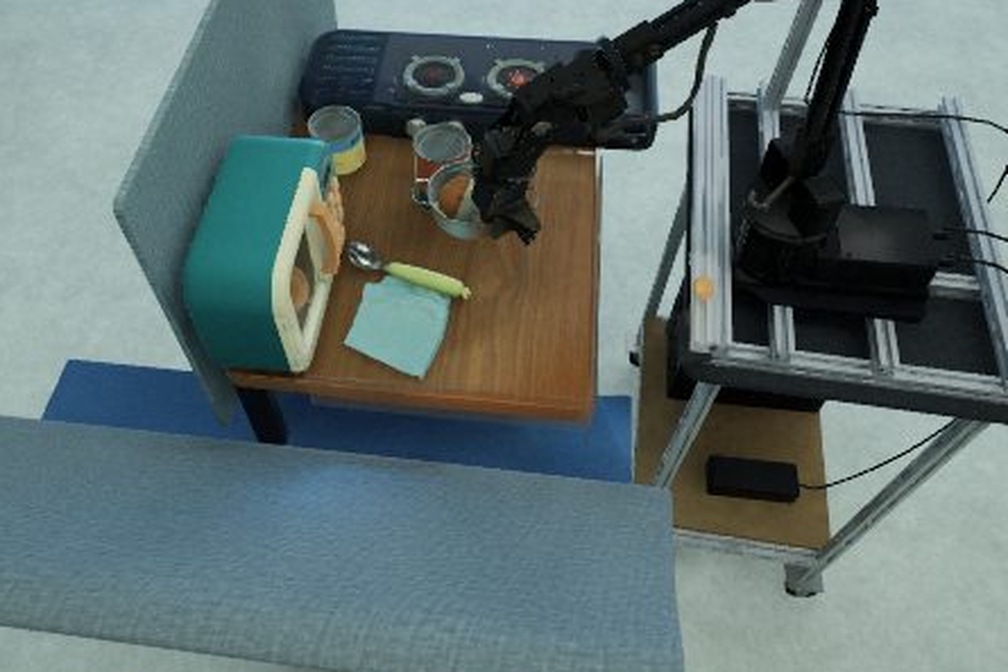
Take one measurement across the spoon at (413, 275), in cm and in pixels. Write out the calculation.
Actual size ≈ 15.5 cm
Endpoints: (346, 249), (468, 297)
Size in pixels = √((468 - 346)² + (297 - 249)²) = 131 px
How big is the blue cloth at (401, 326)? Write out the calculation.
Actual size ≈ 10.4 cm
Endpoints: (358, 310), (443, 341)
Size in pixels = √((443 - 358)² + (341 - 310)²) = 90 px
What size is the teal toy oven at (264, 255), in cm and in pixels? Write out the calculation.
Actual size ≈ 24.5 cm
Endpoints: (233, 366), (298, 138)
Size in pixels = √((298 - 233)² + (366 - 138)²) = 237 px
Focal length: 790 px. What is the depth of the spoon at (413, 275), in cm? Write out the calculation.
Depth = focal length · actual size / size in pixels = 790 · 15.5 / 131 = 93.5 cm
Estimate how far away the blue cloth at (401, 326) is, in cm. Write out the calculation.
Depth = focal length · actual size / size in pixels = 790 · 10.4 / 90 = 91.3 cm
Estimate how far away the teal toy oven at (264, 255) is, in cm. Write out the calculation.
Depth = focal length · actual size / size in pixels = 790 · 24.5 / 237 = 81.7 cm
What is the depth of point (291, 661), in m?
0.526
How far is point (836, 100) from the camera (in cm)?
72.6
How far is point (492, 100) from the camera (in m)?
1.014
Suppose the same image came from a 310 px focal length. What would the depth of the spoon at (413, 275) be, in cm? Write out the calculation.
Depth = focal length · actual size / size in pixels = 310 · 15.5 / 131 = 36.7 cm
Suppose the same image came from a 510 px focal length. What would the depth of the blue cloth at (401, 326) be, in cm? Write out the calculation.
Depth = focal length · actual size / size in pixels = 510 · 10.4 / 90 = 58.9 cm
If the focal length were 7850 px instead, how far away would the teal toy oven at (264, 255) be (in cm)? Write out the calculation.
Depth = focal length · actual size / size in pixels = 7850 · 24.5 / 237 = 811.5 cm
